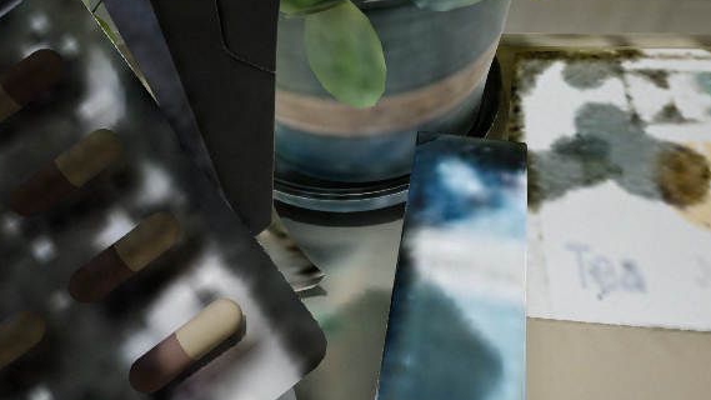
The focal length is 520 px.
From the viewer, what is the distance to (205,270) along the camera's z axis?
8.2cm

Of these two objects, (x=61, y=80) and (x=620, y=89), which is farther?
(x=620, y=89)

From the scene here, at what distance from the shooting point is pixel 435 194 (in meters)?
0.191

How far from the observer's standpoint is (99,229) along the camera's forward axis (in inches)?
3.25

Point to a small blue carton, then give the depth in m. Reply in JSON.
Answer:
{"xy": [472, 288], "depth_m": 0.170}

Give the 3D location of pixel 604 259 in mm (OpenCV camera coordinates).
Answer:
(103, 25, 218)

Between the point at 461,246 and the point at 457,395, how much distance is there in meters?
0.049

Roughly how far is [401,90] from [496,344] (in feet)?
0.305

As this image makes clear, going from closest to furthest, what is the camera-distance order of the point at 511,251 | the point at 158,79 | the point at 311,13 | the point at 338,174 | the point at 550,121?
the point at 158,79
the point at 311,13
the point at 511,251
the point at 338,174
the point at 550,121

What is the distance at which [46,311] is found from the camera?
0.263 feet

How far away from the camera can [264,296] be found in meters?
0.081

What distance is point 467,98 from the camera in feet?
0.729

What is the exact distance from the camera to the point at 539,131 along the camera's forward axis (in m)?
0.259

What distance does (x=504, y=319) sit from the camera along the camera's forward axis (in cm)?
16.4

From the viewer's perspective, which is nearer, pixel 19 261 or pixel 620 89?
pixel 19 261

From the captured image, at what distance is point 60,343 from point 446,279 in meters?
0.119

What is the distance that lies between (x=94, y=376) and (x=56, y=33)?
0.056 metres

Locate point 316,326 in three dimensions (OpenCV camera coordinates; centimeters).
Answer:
(-0.6, 1.9, 8.0)
